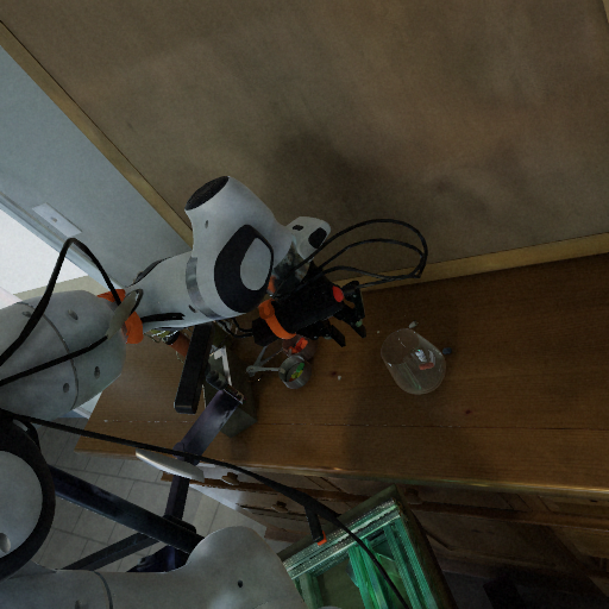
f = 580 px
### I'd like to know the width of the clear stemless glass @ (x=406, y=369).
11.2 centimetres

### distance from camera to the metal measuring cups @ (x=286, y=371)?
119.2 centimetres

